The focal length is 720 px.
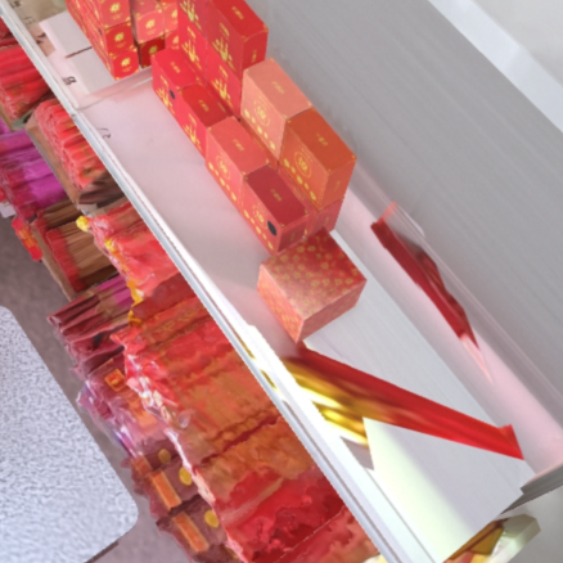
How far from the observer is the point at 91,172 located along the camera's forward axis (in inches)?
73.20

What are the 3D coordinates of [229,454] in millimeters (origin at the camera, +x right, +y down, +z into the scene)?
(-118, 391, 1629)

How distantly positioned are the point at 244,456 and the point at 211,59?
0.871 m

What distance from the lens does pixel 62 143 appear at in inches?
72.02

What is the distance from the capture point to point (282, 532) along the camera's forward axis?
158.8 centimetres

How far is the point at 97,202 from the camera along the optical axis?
77.47 inches

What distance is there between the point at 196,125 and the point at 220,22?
0.250 metres

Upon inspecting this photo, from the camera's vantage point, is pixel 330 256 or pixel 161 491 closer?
pixel 330 256

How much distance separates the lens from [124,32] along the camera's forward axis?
1.541 meters

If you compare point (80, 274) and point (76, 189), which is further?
point (80, 274)

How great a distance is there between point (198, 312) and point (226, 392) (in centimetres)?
20.6

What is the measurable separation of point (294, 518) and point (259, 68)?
0.973 meters

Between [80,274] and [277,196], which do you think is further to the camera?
[80,274]

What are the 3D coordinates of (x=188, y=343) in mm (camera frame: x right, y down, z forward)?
(-220, 147, 1696)

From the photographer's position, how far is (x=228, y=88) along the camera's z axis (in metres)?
1.461

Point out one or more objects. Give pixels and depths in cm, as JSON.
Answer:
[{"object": "red incense packs", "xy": [124, 220], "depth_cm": 176.6}, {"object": "tall red box", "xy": [224, 25], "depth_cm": 132.8}]

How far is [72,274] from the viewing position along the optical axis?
2.264 metres

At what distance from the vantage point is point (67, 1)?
1.689 m
